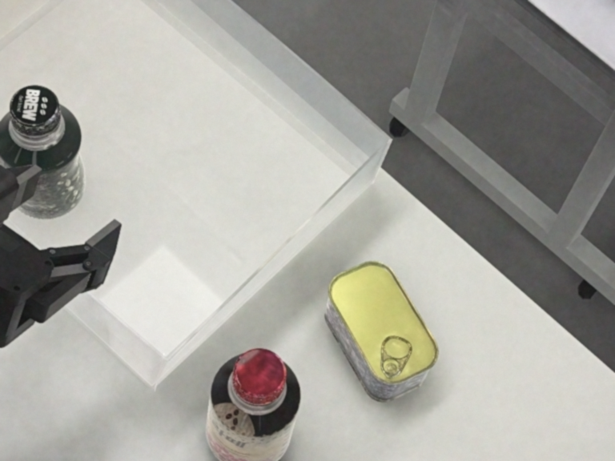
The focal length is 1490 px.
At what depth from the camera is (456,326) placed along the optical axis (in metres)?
1.21

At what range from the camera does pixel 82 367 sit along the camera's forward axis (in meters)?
1.17

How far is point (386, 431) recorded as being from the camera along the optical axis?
3.830 ft

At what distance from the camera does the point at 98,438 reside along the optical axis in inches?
44.95

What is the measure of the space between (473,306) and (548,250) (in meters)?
0.94

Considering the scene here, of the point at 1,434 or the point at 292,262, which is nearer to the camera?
the point at 1,434

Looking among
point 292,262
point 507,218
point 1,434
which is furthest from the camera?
point 507,218

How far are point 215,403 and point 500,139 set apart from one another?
123.1 cm

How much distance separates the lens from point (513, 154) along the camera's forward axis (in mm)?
2206

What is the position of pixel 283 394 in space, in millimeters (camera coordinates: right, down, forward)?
(-17, 117, 1058)

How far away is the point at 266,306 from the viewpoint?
1.21 metres

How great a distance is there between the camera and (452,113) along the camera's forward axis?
2228 mm

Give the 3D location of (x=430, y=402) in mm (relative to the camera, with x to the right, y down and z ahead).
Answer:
(97, 136, 1182)

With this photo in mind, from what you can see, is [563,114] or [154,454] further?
[563,114]

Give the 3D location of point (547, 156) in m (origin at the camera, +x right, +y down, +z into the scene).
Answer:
(0.355, -0.110, 2.210)

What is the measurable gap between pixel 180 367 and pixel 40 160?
0.20m

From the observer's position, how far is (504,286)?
1235 mm

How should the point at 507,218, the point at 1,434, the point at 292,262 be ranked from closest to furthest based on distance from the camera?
the point at 1,434 → the point at 292,262 → the point at 507,218

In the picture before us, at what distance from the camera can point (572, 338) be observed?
4.002ft

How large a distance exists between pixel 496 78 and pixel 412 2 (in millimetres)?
180

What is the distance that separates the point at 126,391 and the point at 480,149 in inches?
45.02

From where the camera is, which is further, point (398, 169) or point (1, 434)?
point (398, 169)

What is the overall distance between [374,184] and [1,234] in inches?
15.21
